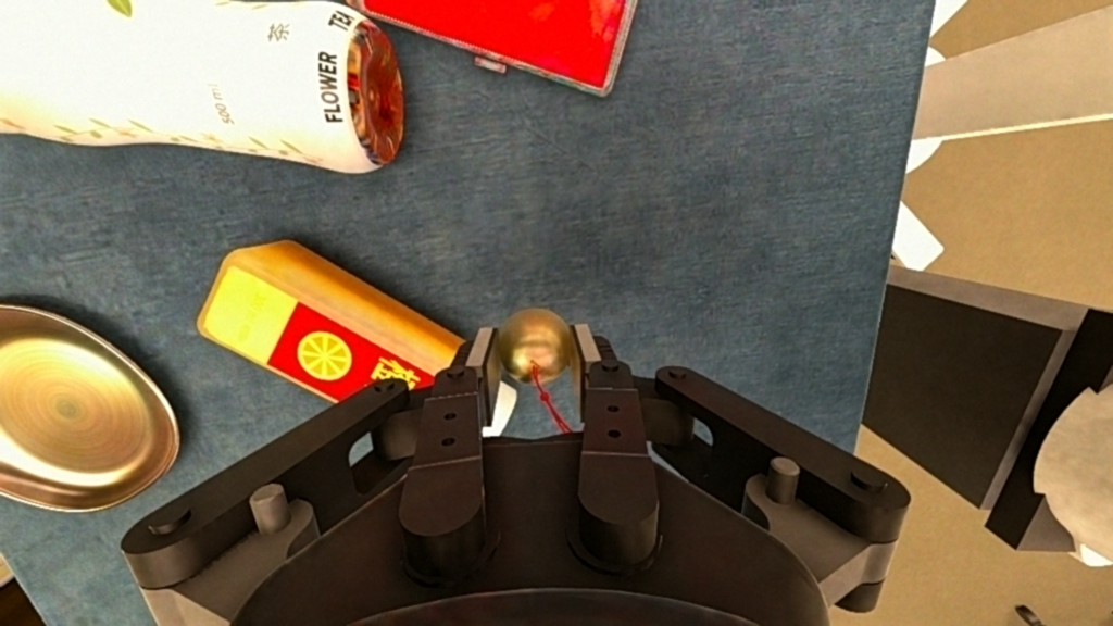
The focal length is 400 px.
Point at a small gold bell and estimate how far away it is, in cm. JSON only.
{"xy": [537, 336], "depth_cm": 14.6}
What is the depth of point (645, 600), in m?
0.029
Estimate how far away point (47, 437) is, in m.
0.243
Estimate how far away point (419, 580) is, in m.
0.055
